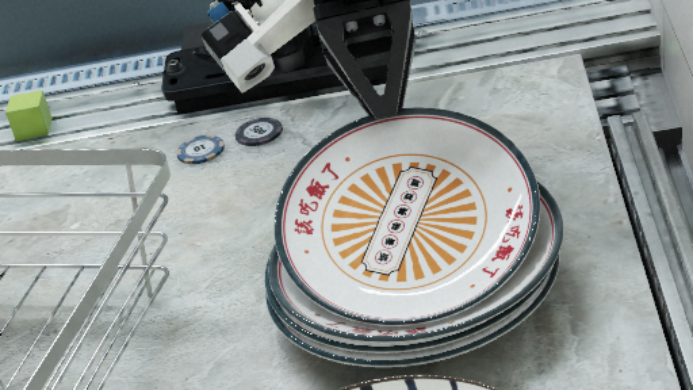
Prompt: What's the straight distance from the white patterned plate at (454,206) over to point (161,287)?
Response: Roughly 8.3 inches

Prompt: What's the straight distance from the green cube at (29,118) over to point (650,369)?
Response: Roughly 24.3 inches

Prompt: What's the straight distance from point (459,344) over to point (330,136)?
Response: Roughly 7.6 inches

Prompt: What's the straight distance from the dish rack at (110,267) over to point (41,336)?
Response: Roughly 6.5 inches

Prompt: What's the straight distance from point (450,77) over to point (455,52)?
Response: Roughly 1.5 inches

